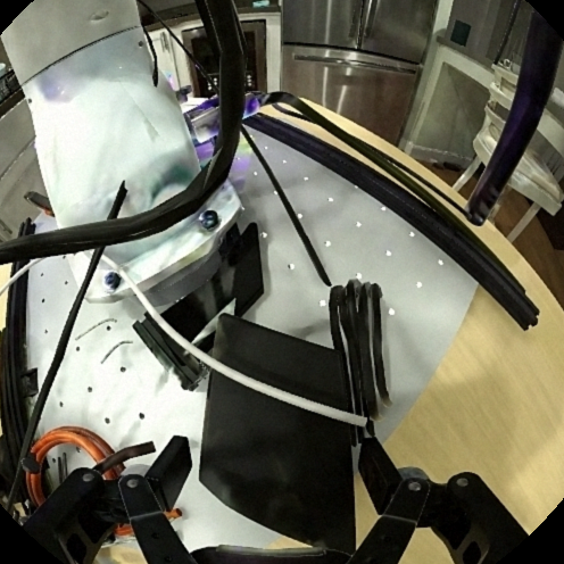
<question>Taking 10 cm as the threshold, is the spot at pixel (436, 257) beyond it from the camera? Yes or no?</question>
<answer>Yes</answer>
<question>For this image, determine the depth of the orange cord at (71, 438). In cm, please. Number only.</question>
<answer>11.4</answer>
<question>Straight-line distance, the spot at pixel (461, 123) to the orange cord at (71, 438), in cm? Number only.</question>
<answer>211.5</answer>
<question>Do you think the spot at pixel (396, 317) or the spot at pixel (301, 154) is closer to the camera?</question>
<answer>spot at pixel (396, 317)</answer>
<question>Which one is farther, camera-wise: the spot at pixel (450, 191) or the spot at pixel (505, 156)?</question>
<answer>spot at pixel (450, 191)</answer>
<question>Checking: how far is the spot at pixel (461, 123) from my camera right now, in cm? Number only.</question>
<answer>116.8</answer>
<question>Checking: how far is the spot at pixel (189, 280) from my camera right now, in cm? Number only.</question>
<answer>17.9</answer>
